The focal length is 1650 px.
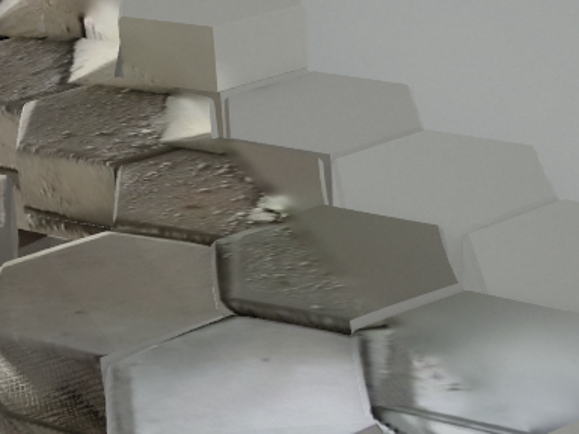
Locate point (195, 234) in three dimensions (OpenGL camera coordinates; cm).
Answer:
(-8.2, -1.5, -143.9)

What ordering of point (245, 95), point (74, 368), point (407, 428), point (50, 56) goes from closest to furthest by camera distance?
point (407, 428)
point (74, 368)
point (245, 95)
point (50, 56)

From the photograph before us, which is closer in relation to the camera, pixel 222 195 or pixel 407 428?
pixel 407 428

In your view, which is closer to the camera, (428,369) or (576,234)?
(428,369)

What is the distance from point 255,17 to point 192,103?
11.5 centimetres

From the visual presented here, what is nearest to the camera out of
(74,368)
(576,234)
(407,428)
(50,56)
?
(407,428)

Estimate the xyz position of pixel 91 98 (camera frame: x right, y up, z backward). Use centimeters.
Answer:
(-20.6, 12.3, -171.7)

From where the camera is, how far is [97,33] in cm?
189.7

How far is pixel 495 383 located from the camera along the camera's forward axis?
1194mm

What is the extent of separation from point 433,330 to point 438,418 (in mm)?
123

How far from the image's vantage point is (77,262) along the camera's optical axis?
140.7 cm

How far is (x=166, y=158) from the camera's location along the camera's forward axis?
1.578 meters

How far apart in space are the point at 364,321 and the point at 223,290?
0.410 ft

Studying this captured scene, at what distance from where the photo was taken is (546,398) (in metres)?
1.175

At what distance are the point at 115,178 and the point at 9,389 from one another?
31.4 centimetres

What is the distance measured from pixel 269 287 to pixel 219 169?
245mm

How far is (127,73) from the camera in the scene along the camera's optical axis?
1776mm

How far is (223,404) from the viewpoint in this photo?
1.202 m

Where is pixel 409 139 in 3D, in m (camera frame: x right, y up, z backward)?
(0.117, 0.076, -1.611)

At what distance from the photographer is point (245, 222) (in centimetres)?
145.8

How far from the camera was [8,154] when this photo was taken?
5.782 ft

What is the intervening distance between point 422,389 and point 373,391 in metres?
0.036

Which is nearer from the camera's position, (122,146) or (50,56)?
(122,146)
